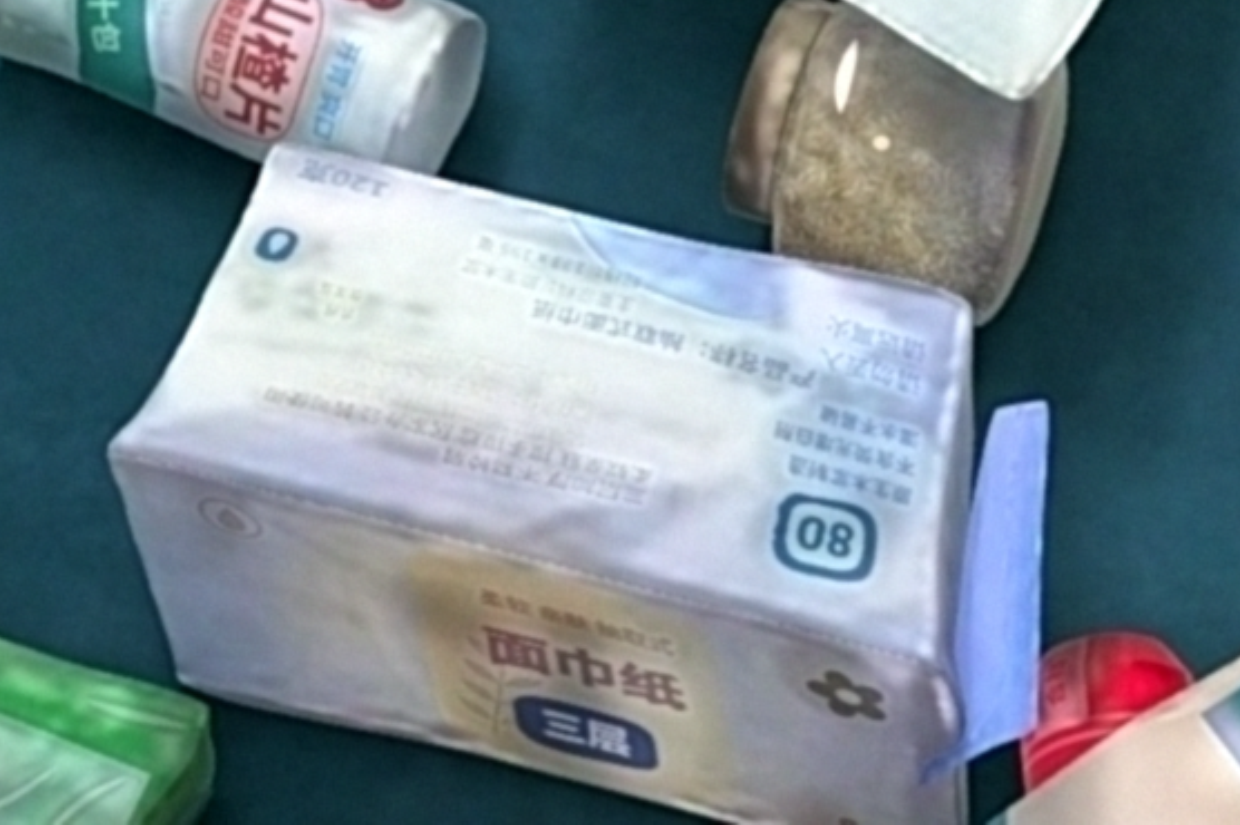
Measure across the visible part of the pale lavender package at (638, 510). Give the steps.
Actual span ≈ 21.9 cm
Edge pixels: (147, 401), (1039, 599)
Span in pixels = sqrt((1039 - 147)^2 + (599 - 401)^2) = 914 px
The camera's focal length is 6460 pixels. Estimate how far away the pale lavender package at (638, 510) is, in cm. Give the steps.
Depth = focal length * actual span / span in pixels = 6460 * 21.9 / 914 = 154.8 cm
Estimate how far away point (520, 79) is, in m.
1.719
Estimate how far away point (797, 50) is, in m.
1.647
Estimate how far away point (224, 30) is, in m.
1.664
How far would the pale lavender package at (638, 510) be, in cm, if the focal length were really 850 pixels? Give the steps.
Depth = focal length * actual span / span in pixels = 850 * 21.9 / 914 = 20.4 cm
